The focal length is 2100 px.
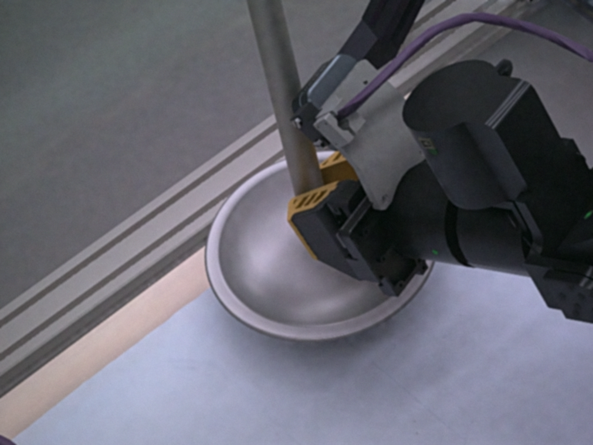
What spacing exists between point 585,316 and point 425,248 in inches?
4.92

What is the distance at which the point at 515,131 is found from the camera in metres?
1.090

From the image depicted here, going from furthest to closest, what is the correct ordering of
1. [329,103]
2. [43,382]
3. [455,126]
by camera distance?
[43,382]
[329,103]
[455,126]

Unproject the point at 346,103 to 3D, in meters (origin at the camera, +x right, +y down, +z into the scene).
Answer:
(0.028, -0.066, 1.160)

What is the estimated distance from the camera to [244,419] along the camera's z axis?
1.321m

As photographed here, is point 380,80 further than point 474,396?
No

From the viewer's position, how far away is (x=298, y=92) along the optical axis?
1.210 m

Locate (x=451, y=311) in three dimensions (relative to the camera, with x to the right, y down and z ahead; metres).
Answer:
(0.099, 0.057, 1.344)

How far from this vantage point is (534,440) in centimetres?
127.2

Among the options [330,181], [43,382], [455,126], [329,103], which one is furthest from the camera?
[43,382]

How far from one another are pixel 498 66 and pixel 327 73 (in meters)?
0.112

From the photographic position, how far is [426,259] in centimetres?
121.3

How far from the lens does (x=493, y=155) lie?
1.100 metres

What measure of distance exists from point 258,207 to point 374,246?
15.3 cm

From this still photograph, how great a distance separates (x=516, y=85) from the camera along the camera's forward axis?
1.095 metres

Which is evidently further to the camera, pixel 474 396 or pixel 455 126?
pixel 474 396

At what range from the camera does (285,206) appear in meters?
1.336

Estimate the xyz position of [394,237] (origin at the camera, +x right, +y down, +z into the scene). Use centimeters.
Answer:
(5.6, 0.9, 121.1)

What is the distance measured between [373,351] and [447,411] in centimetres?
6.8

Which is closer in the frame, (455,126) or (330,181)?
(455,126)

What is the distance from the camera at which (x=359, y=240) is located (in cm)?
120.1

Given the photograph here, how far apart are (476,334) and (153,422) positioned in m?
0.212

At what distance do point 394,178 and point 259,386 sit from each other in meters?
0.201
